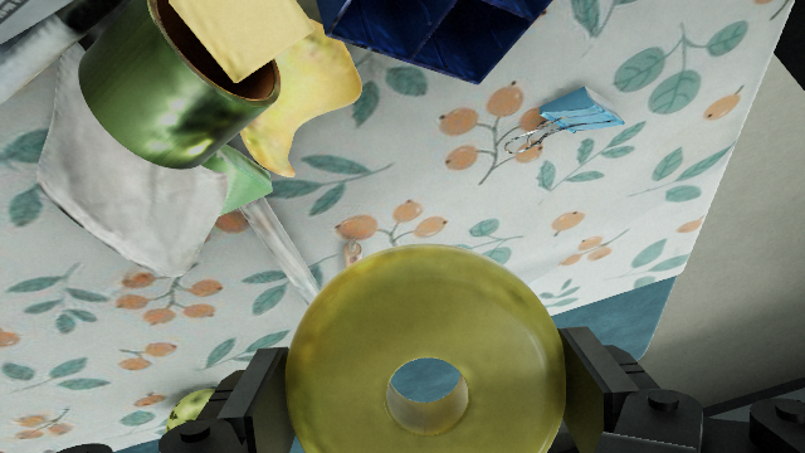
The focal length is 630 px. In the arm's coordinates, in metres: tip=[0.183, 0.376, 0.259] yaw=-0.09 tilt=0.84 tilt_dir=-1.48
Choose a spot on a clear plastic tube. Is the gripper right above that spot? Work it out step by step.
Clear plastic tube: at (293, 258)
Going straight down, the gripper lands: above the picture
Offset right in the picture ≈ -0.046 m
Offset up in the picture ≈ -0.189 m
Picture right, in the arm's axes = (cos(yaw), sin(yaw)) = (cos(-0.09), sin(-0.09)) = (0.996, -0.090)
Picture up, in the arm's axes = (-sin(yaw), cos(yaw)) = (0.090, 0.996)
Move = offset right × picture right + offset up × picture up = -0.046 × (0.996, -0.090) + (-0.189) × (0.090, 0.996) = (-0.063, -0.184) m
New position = tip + move = (0.183, 0.376) + (-0.063, -0.184) = (0.120, 0.192) m
Length of the move = √((-0.063)² + (-0.184)²) = 0.194 m
Lined up (within 0.02 m)? 0.194 ≥ 0.02, so no
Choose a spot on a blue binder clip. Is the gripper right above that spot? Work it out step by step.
Blue binder clip: at (570, 117)
Going straight down, the gripper lands: above the picture
Offset right in the picture ≈ 0.122 m
Offset up in the picture ≈ -0.117 m
Picture right, in the arm's axes = (cos(yaw), sin(yaw)) = (cos(-0.09), sin(-0.09)) = (0.996, -0.090)
Picture up, in the arm's axes = (-sin(yaw), cos(yaw)) = (0.090, 0.996)
Move = offset right × picture right + offset up × picture up = 0.122 × (0.996, -0.090) + (-0.117) × (0.090, 0.996) = (0.111, -0.128) m
New position = tip + move = (0.183, 0.376) + (0.111, -0.128) = (0.294, 0.248) m
Length of the move = √(0.111² + (-0.128)²) = 0.169 m
Lined up (within 0.02 m)? 0.169 ≥ 0.02, so no
